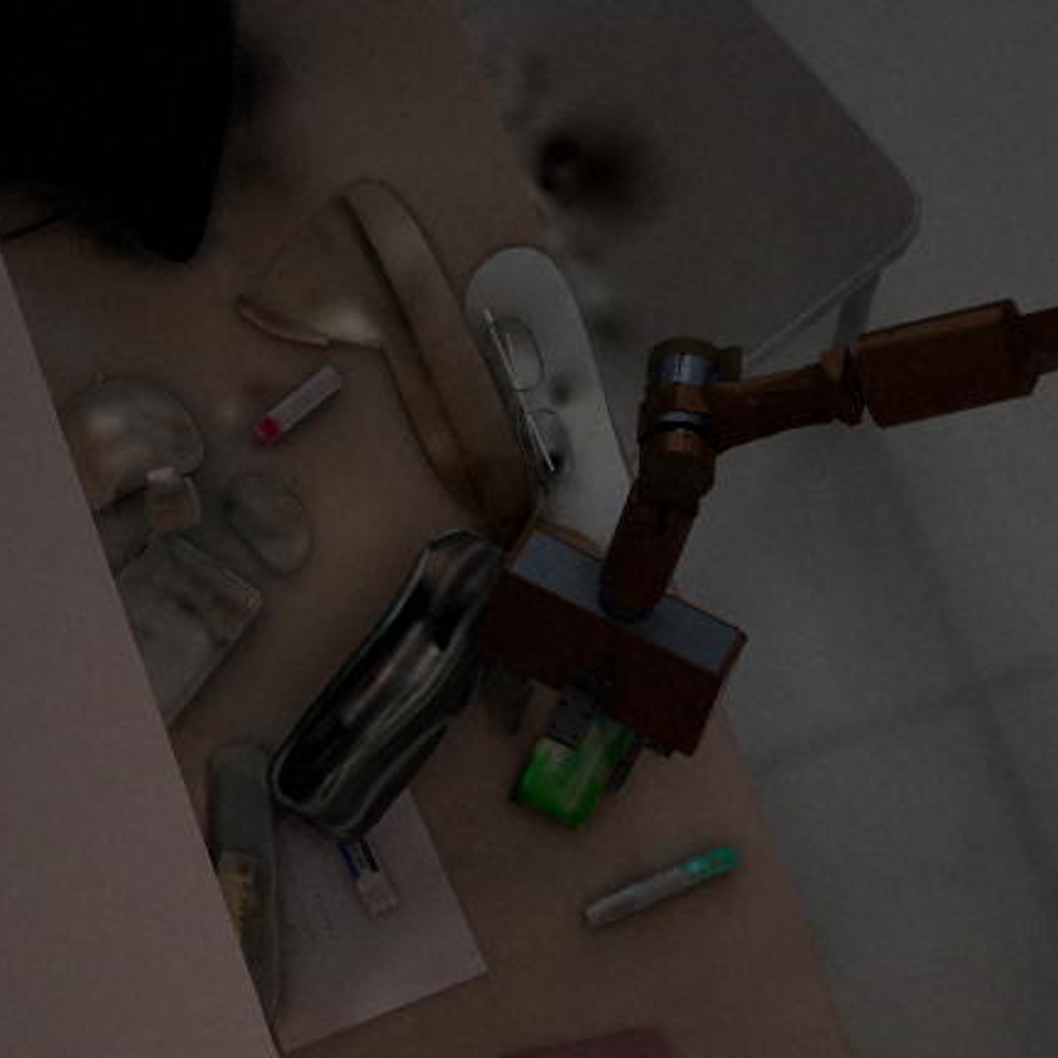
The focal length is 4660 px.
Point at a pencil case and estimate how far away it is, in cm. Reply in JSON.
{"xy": [424, 672], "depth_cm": 295.6}
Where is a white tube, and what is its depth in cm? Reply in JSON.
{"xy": [265, 427], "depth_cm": 307.1}
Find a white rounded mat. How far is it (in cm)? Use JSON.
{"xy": [532, 295], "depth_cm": 312.2}
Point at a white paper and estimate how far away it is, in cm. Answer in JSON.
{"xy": [336, 953], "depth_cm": 298.8}
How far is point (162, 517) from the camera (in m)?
3.002
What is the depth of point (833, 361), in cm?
277.8
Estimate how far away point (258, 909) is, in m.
2.980
